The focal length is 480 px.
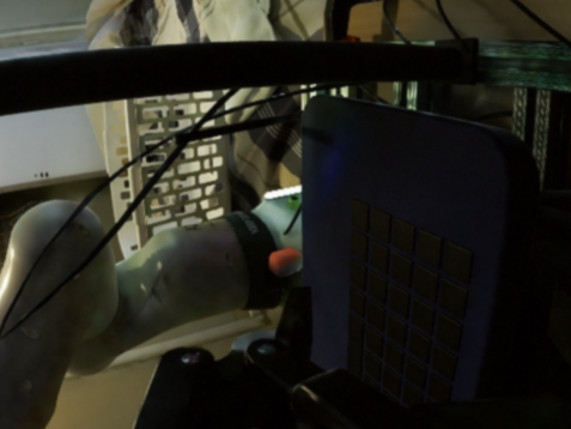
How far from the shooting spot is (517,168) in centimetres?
17.4

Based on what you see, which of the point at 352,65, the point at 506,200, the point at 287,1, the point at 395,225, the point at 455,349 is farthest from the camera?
the point at 287,1

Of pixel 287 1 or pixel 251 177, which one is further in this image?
pixel 251 177

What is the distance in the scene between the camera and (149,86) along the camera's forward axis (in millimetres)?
263

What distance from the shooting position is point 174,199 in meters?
1.540

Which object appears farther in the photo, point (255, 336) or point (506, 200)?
point (506, 200)

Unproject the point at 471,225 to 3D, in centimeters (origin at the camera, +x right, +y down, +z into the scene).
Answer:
(8.0, 0.5, 19.6)

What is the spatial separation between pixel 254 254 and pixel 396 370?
0.282 m

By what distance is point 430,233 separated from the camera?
0.219 meters

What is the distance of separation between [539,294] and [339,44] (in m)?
0.213

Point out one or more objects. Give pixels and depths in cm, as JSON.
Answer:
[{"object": "white folded towel", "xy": [244, 16], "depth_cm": 87.2}]

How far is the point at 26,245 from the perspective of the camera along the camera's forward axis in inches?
15.02

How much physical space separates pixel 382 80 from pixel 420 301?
7.33 inches

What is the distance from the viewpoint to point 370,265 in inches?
10.53

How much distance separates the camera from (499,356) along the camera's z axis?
0.207 m

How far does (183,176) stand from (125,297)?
1.884ft

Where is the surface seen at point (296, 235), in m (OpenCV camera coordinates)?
(0.012, 0.023, 0.524)

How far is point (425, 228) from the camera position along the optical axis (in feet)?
0.731
